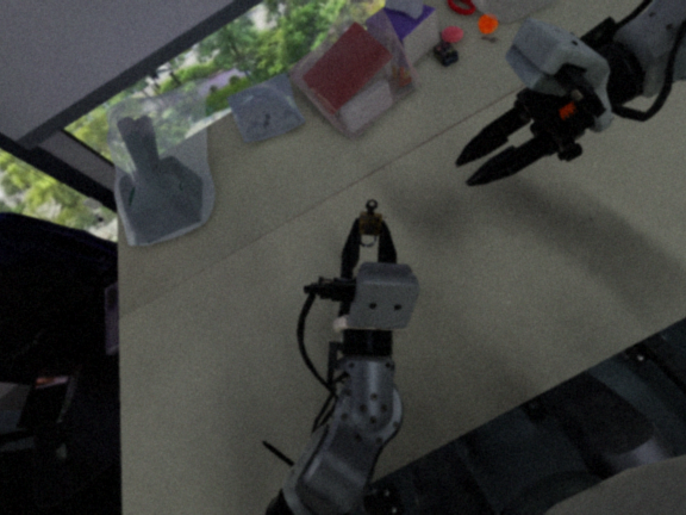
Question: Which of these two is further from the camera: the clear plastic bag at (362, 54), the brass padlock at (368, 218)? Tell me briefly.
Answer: Probably the clear plastic bag.

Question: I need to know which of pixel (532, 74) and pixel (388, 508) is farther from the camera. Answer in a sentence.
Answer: Pixel (388, 508) sits farther back.

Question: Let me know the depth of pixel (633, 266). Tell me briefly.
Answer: Looks like 336 mm.

